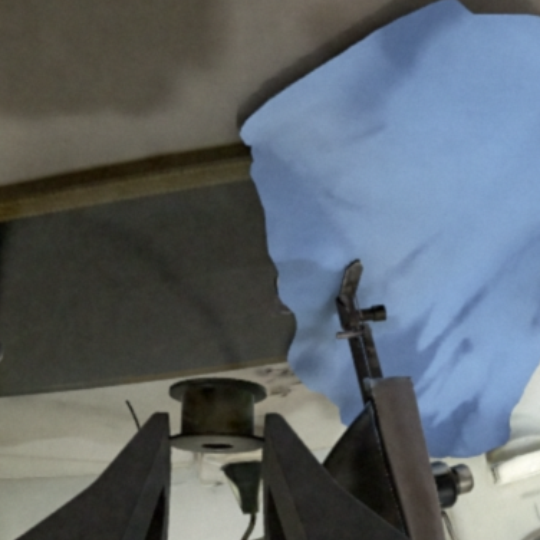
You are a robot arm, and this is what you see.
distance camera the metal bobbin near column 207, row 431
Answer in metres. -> 0.103 metres
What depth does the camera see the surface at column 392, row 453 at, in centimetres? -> 22.0 centimetres
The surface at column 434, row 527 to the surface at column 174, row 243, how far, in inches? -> 6.4 inches
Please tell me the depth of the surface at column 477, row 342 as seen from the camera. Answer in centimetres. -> 34.0 centimetres
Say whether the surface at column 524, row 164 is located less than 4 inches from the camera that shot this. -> no
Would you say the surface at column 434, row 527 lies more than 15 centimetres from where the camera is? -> yes
